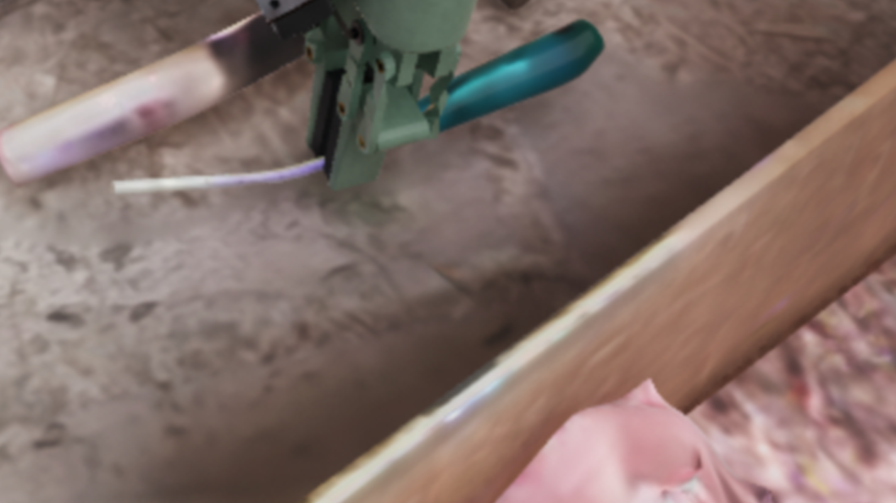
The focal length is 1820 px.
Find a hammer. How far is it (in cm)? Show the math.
Location: (98, 111)
Opposite edges: (139, 71), (165, 128)
Apparent size = √((165 - 139)² + (128 - 71)²) = 63 px
Actual size ≈ 2.9 cm
Depth = focal length × actual size / apparent size = 1820 × 2.9 / 63 = 83.8 cm
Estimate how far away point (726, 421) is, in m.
0.664
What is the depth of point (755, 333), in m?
0.676
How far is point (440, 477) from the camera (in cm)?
54.1
